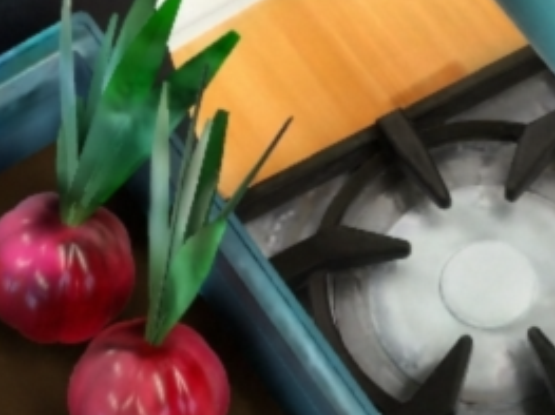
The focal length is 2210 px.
1. Which lies at the greater depth: the surface at (53, 108) or the surface at (193, 249)?
surface at (53, 108)
2. How far from the camera would you say the red round vegetable at (148, 371) is? [cm] Just the number.
55.8
3. How far does the surface at (281, 363) lie from the point of view of this shot? [cm] Just the number.
58.6
4. Guess how far the surface at (313, 83) is from the lens. [cm] Just the number.
79.1
5. Looking at this photo, would you say the surface at (545, 114) is nearer to the camera than the surface at (26, 336)?
nope
6. depth of the surface at (539, 87)
[cm] Just the number.
76.7
7. How much is the distance from the surface at (193, 249) to the red round vegetable at (148, 371)? [cm] Just the number.
4.4
8. Give the 3D distance separating the surface at (281, 363) and the surface at (545, 114). [cm] Just the number.
19.0
